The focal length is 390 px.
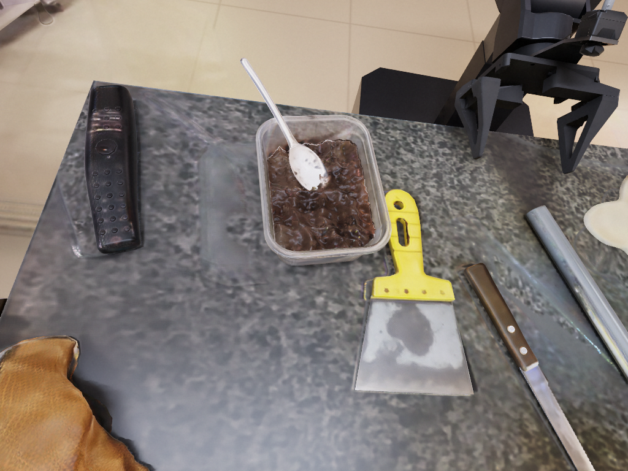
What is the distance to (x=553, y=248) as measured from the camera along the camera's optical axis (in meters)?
0.426

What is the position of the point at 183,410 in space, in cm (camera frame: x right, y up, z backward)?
(-11.3, -15.2, -33.4)

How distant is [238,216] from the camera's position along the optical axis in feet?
1.363

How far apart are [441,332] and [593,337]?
16.8 centimetres

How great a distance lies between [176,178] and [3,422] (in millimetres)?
258

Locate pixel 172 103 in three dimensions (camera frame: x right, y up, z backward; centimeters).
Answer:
(-17.1, 16.0, -46.7)

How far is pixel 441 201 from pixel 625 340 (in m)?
0.226

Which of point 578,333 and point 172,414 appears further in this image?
point 578,333

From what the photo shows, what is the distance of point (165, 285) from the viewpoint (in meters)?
0.376

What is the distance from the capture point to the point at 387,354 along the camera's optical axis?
371 mm

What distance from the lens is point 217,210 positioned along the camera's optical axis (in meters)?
0.415

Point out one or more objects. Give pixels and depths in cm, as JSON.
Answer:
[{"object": "yellow handled scraper", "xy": [396, 340], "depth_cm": 37.7}, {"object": "white plastic spoon", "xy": [301, 166], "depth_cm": 40.7}, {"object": "long grey cylinder", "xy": [611, 322], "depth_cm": 39.0}, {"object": "serrated knife", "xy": [491, 306], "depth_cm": 39.4}, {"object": "black remote control", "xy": [115, 109], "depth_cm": 41.2}]

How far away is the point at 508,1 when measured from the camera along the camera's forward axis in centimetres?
42.8

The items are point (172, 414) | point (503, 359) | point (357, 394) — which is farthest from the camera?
point (503, 359)

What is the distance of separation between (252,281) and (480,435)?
256mm

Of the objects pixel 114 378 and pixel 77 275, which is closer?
pixel 114 378

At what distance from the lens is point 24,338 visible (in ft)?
1.125

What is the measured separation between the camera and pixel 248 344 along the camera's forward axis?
36.2cm
